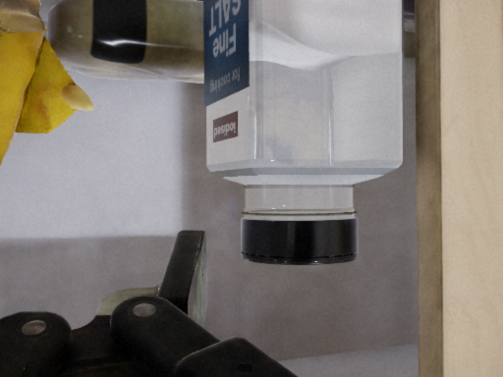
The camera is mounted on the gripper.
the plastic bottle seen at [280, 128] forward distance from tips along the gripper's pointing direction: 8.7 cm
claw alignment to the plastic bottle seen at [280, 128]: 2.3 cm to the left; 1.0 cm up
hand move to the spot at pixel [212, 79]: 5.5 cm to the left; 2.0 cm up; 14.0 cm forward
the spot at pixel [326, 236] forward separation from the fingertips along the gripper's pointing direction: 8.8 cm
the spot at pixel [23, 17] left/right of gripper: left
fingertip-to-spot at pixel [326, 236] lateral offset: 0.2 cm to the left
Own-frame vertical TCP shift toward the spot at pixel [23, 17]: up
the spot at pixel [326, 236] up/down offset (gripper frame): 3.8 cm down
